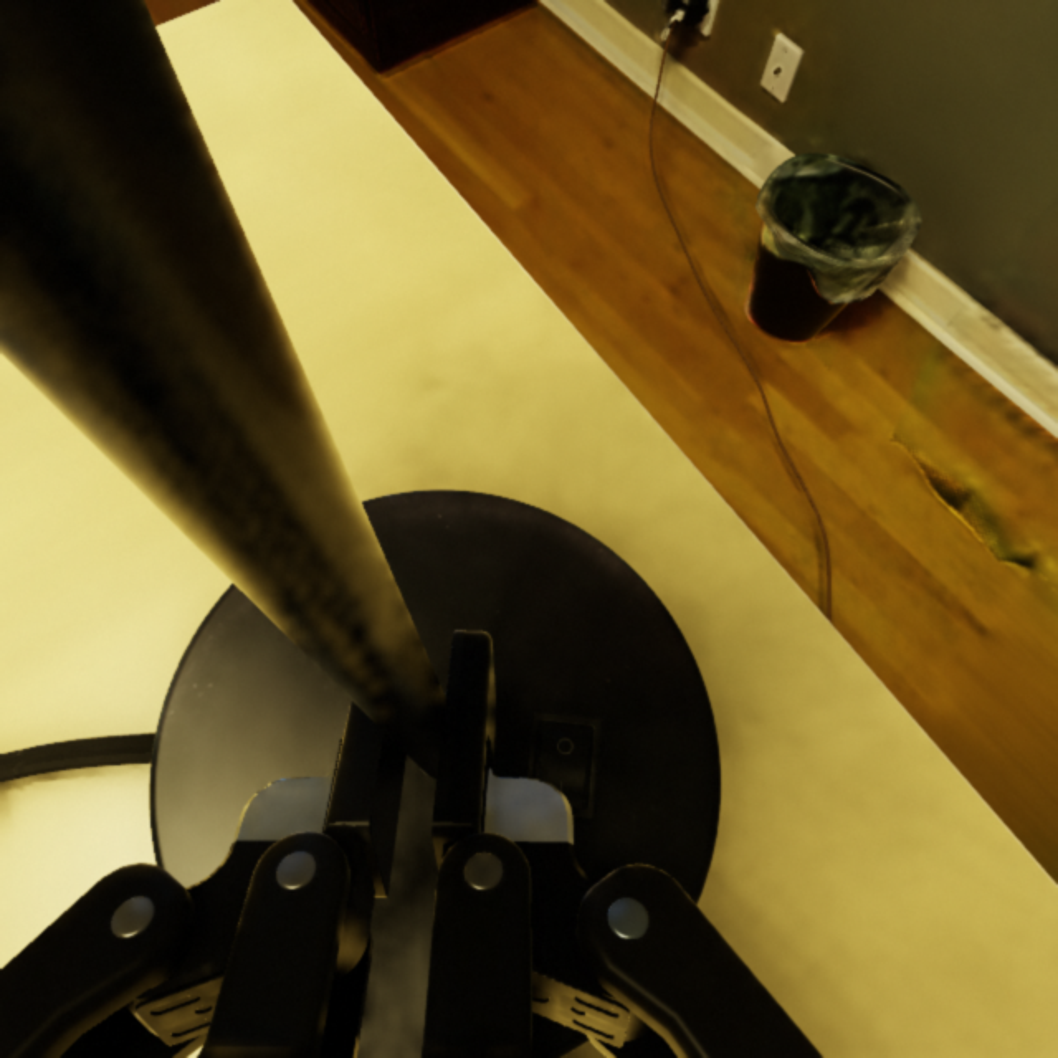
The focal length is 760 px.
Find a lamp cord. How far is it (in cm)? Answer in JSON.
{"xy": [70, 756], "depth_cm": 17.6}
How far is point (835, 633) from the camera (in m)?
0.21
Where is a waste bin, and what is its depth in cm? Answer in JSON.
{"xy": [809, 220], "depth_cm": 145.2}
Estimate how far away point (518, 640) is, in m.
0.17
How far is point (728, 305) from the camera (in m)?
1.58
